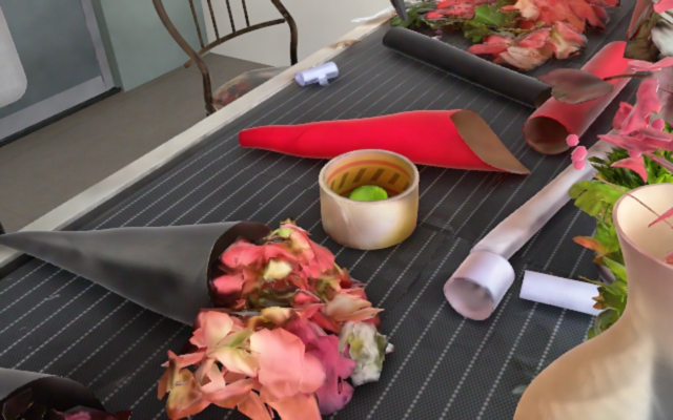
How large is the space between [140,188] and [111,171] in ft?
5.868

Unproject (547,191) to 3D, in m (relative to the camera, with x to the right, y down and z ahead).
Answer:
(0.187, -0.016, 0.546)

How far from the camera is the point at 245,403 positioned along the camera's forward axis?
12.67 inches

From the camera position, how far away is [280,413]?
32.9 centimetres

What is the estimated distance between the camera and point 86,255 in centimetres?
46.8

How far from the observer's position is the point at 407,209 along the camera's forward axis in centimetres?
51.1

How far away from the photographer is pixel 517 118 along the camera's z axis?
70.8 centimetres

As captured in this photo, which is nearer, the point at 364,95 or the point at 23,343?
the point at 23,343

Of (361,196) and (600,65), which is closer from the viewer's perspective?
(361,196)

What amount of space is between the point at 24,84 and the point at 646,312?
0.572 m

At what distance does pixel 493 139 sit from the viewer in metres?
0.626

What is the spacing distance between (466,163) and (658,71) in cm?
17.5

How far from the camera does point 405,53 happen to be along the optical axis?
84.7 centimetres

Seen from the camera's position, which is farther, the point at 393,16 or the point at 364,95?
the point at 393,16

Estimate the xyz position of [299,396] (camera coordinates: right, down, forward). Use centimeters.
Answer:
(-2.0, 10.2, 33.8)

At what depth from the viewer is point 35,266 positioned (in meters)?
0.527

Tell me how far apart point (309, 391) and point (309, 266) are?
109mm
